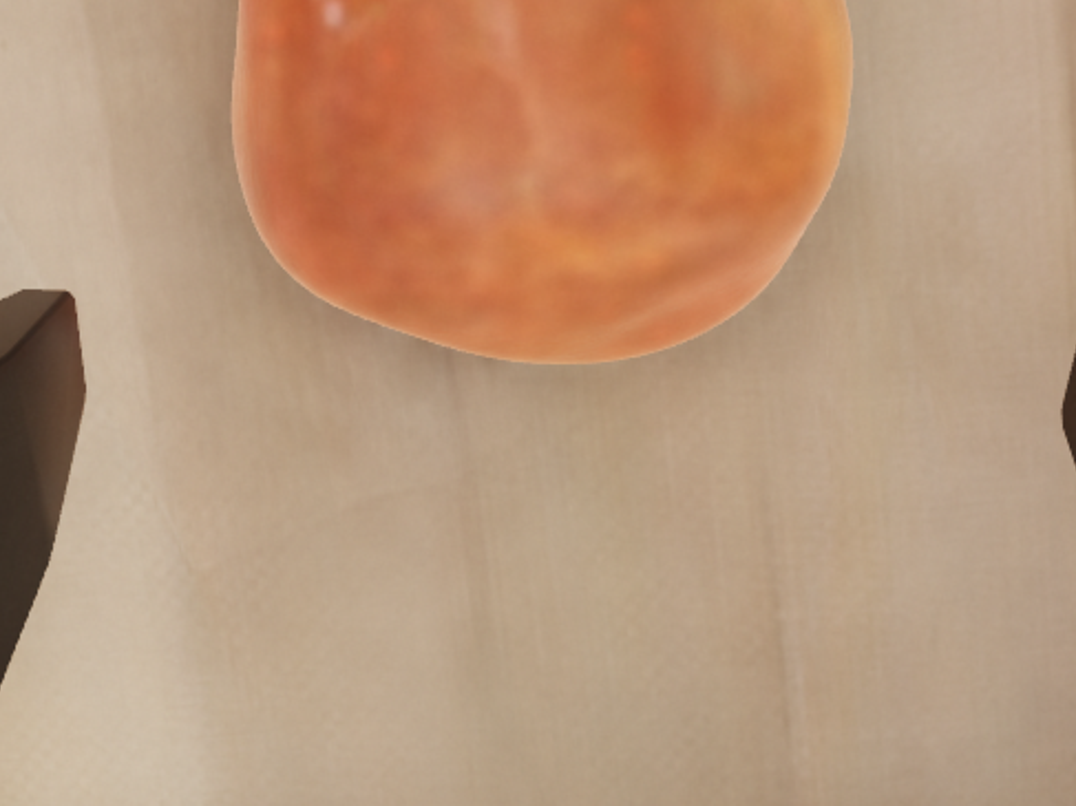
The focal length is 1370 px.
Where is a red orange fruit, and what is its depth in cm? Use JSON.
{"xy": [484, 115], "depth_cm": 13.8}
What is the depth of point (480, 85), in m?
0.138
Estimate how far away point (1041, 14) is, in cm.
19.9
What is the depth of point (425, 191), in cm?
14.1
